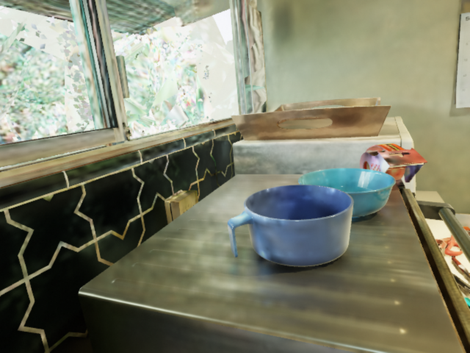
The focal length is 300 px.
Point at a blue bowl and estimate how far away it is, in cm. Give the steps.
Pixel: (277, 221)
Edges: (227, 225), (350, 225)
Span in the image = 350 − 227 = 123 px
Real span ≈ 11.3 cm
Depth = focal length × real span ÷ span in the image = 300 × 11.3 ÷ 123 = 27.6 cm
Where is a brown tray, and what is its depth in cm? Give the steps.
Pixel: (359, 116)
Edges: (234, 122), (386, 116)
Span in the image = √((386 − 234)² + (122 − 116)²) = 152 px
Real span ≈ 33.6 cm
Depth = focal length × real span ÷ span in the image = 300 × 33.6 ÷ 152 = 66.3 cm
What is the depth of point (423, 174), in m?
1.147
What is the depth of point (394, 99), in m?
1.117
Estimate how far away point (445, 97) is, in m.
1.056
